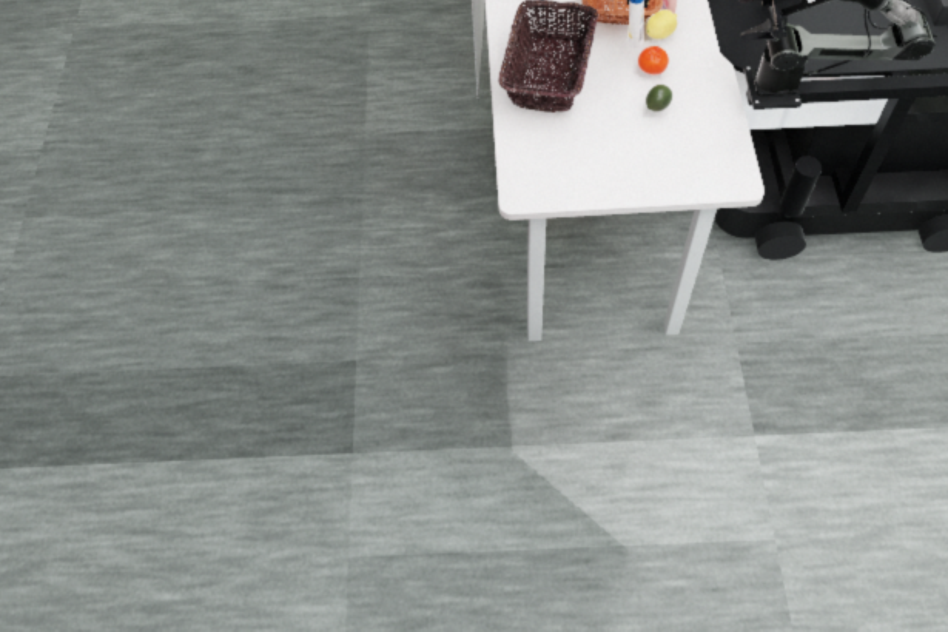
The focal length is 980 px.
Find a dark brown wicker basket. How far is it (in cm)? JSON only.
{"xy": [523, 30], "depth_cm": 245.8}
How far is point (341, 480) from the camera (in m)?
2.658
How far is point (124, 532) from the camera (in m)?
2.603
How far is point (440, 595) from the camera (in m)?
2.483
